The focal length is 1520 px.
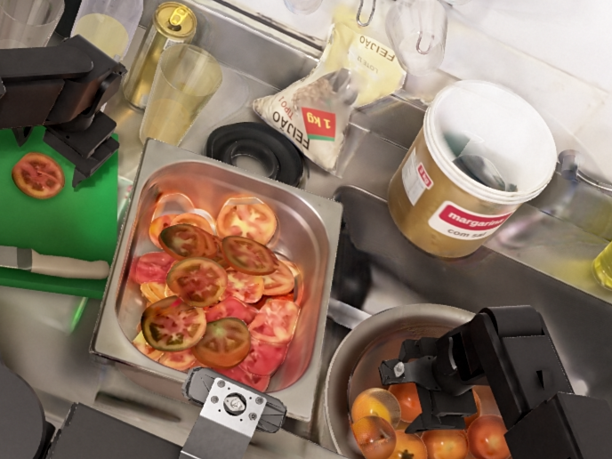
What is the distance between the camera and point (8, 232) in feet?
5.96

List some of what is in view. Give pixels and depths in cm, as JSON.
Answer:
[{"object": "translucent cup", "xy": [169, 104], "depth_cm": 189.4}, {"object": "rectangular steel tray", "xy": [306, 229], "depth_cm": 191.6}]

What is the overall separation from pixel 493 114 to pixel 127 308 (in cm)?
57.9

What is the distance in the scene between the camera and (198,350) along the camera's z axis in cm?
180.5

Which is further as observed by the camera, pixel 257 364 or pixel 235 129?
pixel 235 129

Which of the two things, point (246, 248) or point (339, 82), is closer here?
point (246, 248)

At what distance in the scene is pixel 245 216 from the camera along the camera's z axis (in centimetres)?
193.2

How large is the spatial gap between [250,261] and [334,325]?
37.7 cm

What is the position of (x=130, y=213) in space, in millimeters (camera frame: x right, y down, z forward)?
(-208, -19, 1799)

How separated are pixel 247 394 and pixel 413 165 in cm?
72.8

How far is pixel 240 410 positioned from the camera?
1345mm

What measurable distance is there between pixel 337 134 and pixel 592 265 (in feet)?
1.35

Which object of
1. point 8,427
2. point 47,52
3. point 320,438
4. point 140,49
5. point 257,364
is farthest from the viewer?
point 320,438

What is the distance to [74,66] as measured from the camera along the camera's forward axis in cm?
162.2

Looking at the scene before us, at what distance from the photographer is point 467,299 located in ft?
7.17

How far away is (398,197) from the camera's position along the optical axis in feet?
6.72

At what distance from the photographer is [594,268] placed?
214.2cm

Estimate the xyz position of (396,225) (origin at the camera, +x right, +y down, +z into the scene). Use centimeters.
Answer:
(12.5, -0.5, 211.1)
